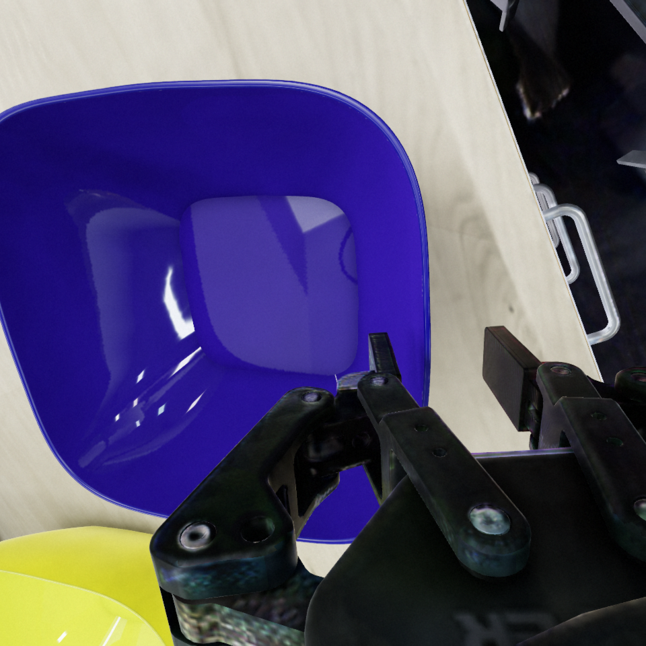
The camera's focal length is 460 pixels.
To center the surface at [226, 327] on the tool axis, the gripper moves 10.2 centimetres to the left and 3.0 centimetres down.
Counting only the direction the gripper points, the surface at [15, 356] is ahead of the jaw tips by 5.0 centimetres.
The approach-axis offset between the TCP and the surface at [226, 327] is 10.9 centimetres.
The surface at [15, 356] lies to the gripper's left.
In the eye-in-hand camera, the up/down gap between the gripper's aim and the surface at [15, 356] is 2.1 centimetres down.
